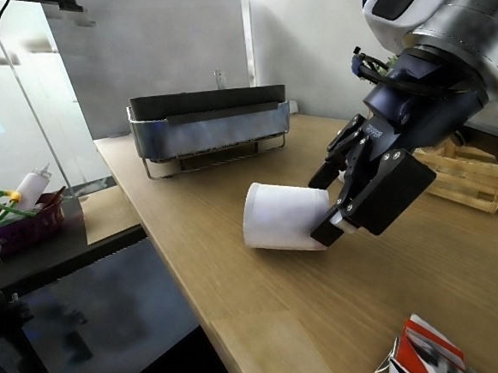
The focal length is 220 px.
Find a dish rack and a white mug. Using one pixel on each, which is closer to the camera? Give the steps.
Dish rack: pixel (238, 127), depth ≈ 42.7 cm
White mug: pixel (288, 207), depth ≈ 21.5 cm
Compare the depths: 21.5 < 42.7
Closer to the camera: white mug
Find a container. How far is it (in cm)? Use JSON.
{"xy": [30, 188], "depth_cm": 61.2}
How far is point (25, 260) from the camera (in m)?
0.540
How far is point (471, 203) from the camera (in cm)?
29.6
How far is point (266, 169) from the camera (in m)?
0.454
